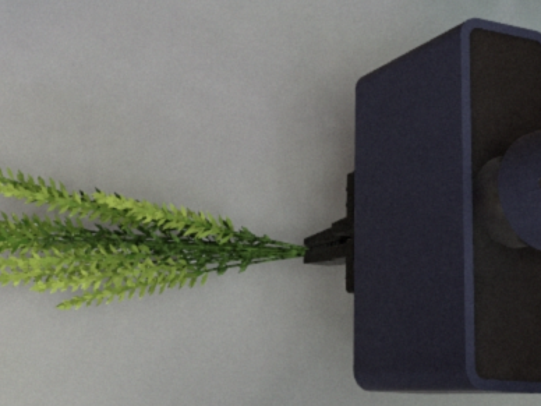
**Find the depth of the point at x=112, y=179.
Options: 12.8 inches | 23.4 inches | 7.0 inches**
23.4 inches

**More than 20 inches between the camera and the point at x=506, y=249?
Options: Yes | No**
No

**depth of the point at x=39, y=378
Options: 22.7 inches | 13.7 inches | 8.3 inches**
22.7 inches

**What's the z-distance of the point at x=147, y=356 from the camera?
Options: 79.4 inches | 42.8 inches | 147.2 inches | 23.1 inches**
23.1 inches

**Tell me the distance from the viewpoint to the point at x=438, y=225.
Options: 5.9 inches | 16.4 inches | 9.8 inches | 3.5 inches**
16.4 inches

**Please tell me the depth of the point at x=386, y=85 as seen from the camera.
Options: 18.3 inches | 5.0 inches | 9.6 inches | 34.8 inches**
18.3 inches

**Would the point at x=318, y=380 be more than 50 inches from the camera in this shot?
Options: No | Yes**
No

